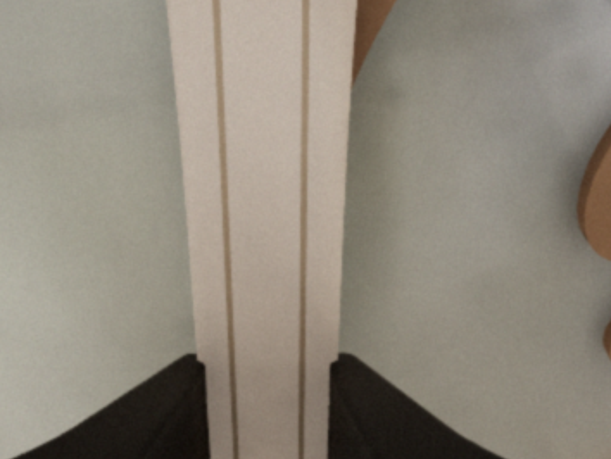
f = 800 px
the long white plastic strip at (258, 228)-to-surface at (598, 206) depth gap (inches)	1.3
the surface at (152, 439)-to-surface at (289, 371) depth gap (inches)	1.0
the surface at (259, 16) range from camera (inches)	2.6
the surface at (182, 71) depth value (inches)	2.7
